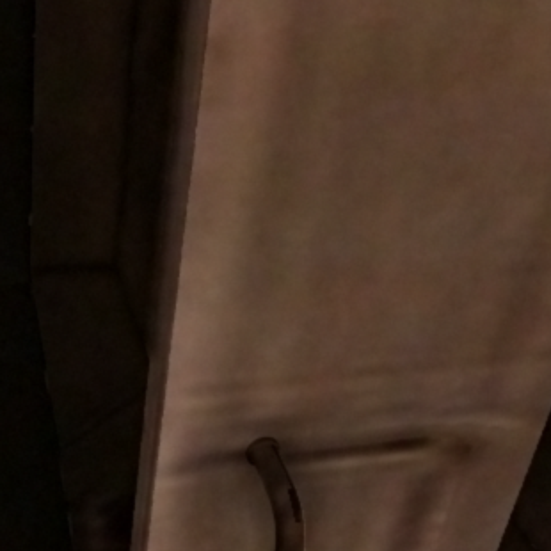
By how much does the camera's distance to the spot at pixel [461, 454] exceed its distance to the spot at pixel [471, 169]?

6.2 cm

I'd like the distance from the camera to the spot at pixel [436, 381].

25.6 cm

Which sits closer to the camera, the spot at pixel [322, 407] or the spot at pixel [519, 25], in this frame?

the spot at pixel [519, 25]

